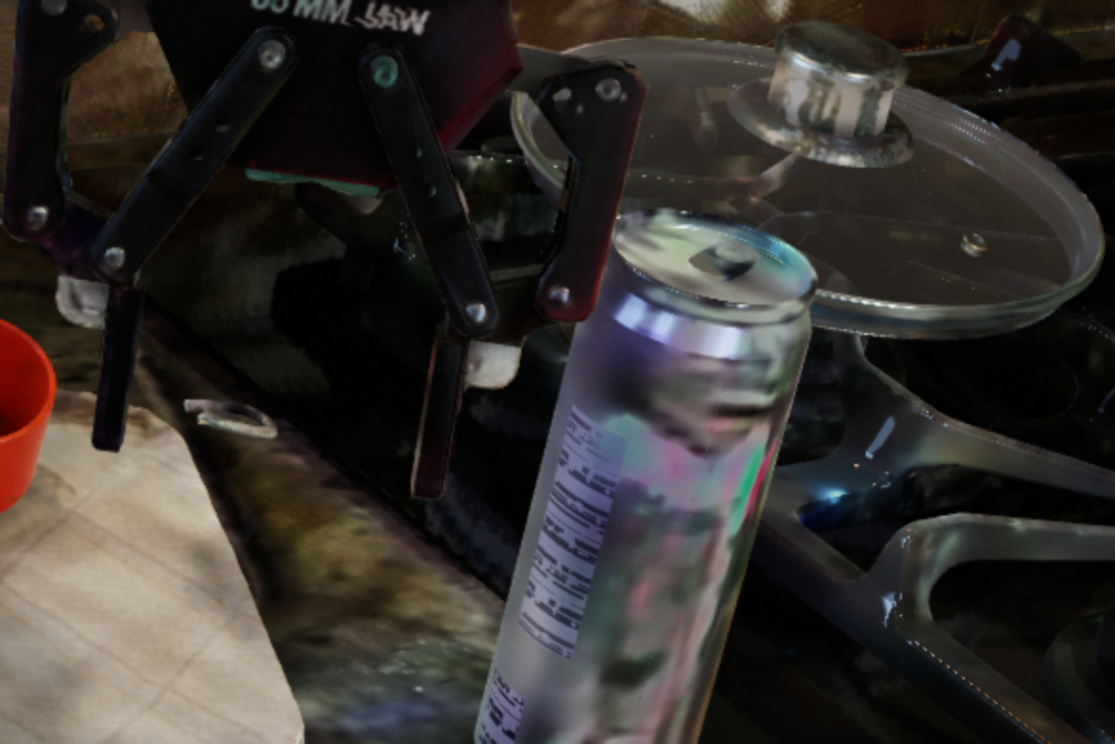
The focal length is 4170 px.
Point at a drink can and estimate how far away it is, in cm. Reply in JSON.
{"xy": [647, 499], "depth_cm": 103.0}
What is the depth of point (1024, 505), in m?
1.296
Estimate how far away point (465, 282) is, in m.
0.933
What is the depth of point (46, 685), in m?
1.069
